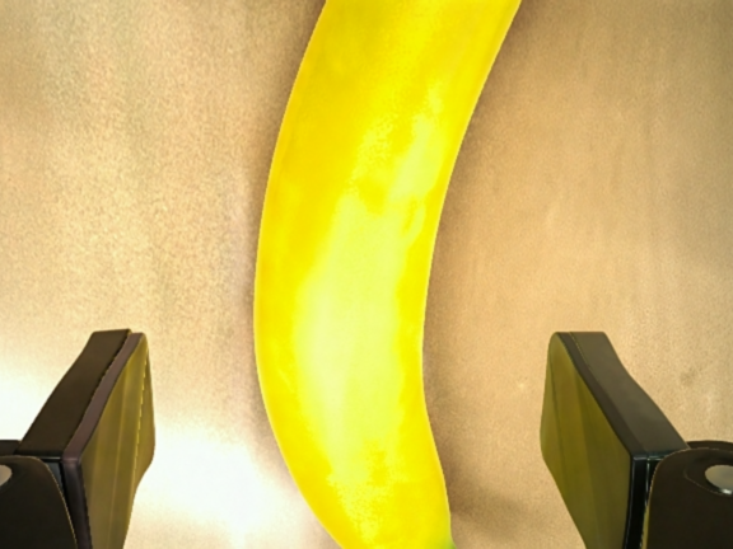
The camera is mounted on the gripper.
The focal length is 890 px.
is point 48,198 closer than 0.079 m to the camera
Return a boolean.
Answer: False
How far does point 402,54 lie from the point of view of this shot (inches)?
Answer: 5.8 in.
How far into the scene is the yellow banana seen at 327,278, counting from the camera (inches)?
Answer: 6.3 in.
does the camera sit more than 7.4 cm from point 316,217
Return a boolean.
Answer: True
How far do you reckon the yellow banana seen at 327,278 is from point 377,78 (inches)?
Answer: 1.4 in.
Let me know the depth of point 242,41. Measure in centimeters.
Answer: 18.1 cm.
